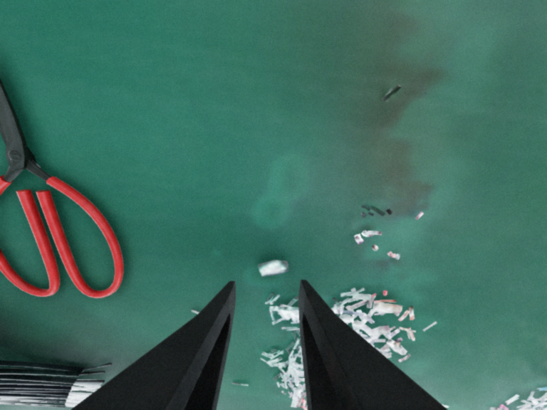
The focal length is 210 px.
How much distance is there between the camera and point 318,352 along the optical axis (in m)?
0.09

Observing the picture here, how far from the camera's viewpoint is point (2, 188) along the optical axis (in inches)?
4.54

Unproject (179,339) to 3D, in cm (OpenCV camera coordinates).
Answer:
(-2.7, 3.9, 6.2)

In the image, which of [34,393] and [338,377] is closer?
[338,377]

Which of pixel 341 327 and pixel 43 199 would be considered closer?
pixel 341 327

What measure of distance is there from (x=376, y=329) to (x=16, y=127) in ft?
0.74

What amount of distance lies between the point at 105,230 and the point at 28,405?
0.19m

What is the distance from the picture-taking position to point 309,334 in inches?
3.66

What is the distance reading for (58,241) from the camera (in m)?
0.12

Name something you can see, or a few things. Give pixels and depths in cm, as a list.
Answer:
- red-handled scissors (13, 130): 10.4 cm
- silver scrap (272, 265): 13.1 cm

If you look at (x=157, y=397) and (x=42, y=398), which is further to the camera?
(x=42, y=398)

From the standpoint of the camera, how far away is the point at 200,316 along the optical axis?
0.245 feet

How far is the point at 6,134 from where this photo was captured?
106mm

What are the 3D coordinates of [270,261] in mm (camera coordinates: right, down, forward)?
(-2, 35, 131)

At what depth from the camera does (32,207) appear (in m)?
0.12

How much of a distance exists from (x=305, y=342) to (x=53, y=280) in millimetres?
158

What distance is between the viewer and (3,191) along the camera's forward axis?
11.9cm
